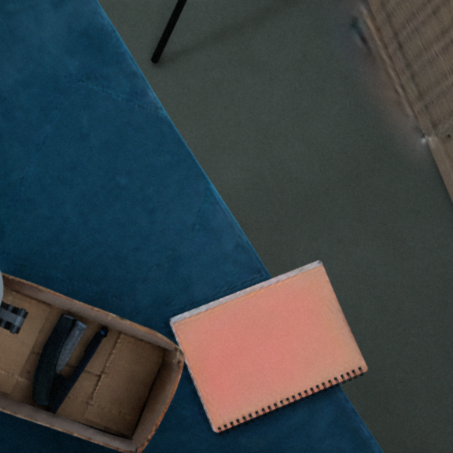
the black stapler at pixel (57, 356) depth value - 1.25 metres
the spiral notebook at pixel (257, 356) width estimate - 0.20 metres
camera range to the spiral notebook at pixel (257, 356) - 1.31 metres
